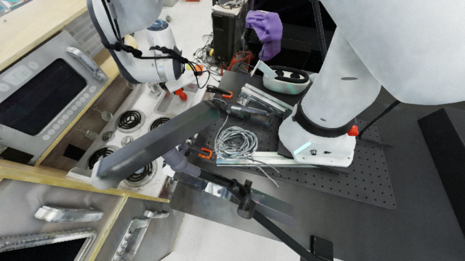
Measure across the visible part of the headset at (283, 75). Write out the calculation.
Physical size ≈ 10.1 cm
Edge pixels: (280, 92), (286, 67)
Size in the image = √((286 − 280)² + (92 − 67)²) = 26 px
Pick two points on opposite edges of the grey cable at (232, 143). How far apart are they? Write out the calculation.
Physical size ≈ 12.4 cm
Edge pixels: (218, 138), (255, 151)
Size in the image = √((255 − 218)² + (151 − 138)²) = 39 px
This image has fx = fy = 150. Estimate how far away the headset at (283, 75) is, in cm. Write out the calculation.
Depth = focal length × physical size ÷ size in the image = 150 × 10.1 ÷ 26 = 58.3 cm
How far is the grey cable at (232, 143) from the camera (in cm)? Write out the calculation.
Depth = focal length × physical size ÷ size in the image = 150 × 12.4 ÷ 39 = 47.7 cm
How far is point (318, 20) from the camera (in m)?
0.55
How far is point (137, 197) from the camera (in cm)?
45.3
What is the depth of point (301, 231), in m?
0.41
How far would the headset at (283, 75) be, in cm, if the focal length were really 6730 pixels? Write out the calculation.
Depth = focal length × physical size ÷ size in the image = 6730 × 10.1 ÷ 26 = 2614.3 cm
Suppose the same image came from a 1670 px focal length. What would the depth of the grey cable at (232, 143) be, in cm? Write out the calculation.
Depth = focal length × physical size ÷ size in the image = 1670 × 12.4 ÷ 39 = 531.0 cm
